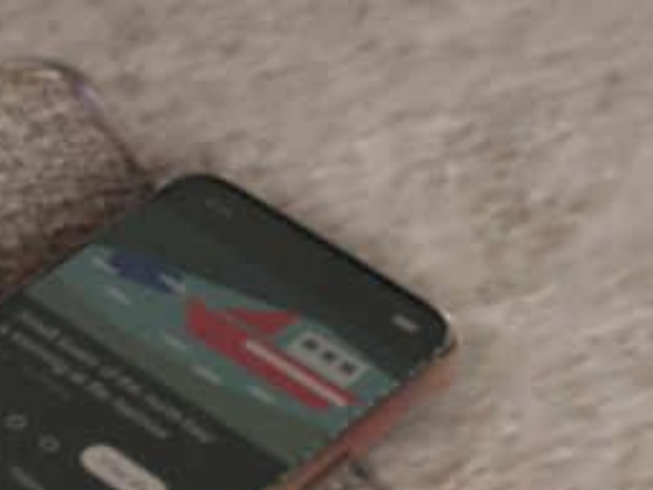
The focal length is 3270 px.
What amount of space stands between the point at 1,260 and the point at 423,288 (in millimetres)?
85

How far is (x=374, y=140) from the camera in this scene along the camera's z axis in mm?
692

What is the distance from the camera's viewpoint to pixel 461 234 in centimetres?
67.3

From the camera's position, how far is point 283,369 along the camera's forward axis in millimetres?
620

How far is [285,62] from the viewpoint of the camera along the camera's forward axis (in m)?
0.709

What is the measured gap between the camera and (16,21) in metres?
0.707

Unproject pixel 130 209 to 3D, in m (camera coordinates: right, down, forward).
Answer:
(-0.039, -0.007, 0.648)

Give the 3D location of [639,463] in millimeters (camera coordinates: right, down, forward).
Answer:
(60, 42, 628)

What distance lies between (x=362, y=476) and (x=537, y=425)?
39 millimetres

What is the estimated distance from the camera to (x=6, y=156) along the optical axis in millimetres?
673

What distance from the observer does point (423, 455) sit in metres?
0.622

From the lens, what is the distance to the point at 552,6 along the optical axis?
737 mm

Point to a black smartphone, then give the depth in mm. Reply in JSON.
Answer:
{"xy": [163, 346], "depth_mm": 620}

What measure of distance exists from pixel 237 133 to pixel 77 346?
0.289 feet
